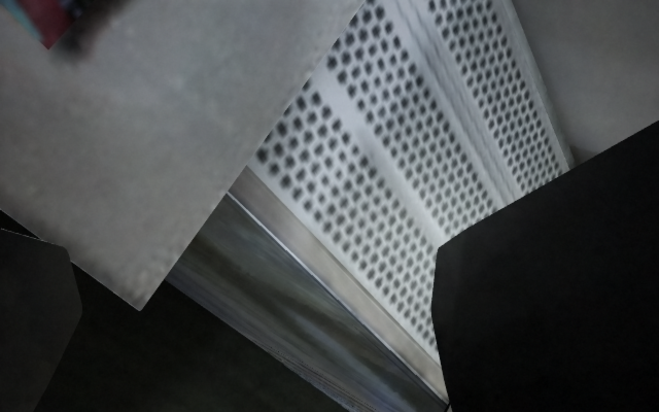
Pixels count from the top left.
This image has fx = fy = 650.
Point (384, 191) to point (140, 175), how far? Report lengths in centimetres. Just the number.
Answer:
8.4
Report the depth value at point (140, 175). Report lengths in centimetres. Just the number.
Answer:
13.3
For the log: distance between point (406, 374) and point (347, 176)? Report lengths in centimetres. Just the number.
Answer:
9.7
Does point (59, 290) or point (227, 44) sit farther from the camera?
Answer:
point (227, 44)
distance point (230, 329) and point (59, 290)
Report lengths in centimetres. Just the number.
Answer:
82.5
